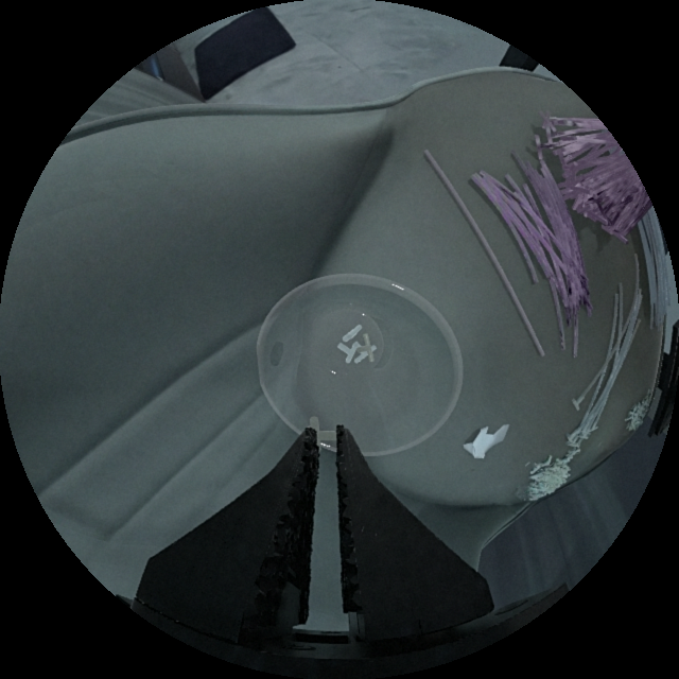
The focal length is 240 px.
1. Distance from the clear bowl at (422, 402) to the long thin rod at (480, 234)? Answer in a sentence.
That's roughly 106 mm.
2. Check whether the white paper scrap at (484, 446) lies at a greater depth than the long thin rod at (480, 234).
yes
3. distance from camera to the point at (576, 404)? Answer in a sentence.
I'd say 124 mm.
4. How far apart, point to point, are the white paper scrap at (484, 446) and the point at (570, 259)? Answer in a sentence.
They're about 160 mm apart.
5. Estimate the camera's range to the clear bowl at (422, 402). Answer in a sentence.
The depth is 128 mm.
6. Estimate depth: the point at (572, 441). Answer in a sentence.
That's 134 mm.
